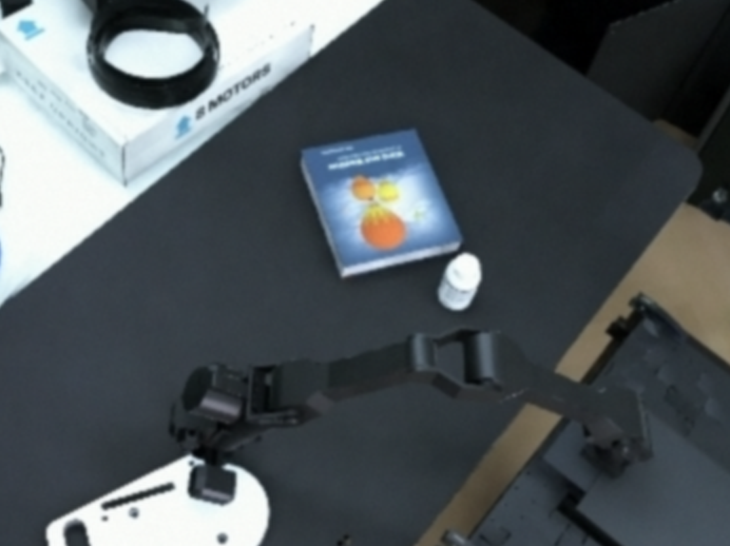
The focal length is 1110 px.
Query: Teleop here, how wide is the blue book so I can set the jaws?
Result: 21 cm
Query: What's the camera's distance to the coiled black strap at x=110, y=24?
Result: 177 cm
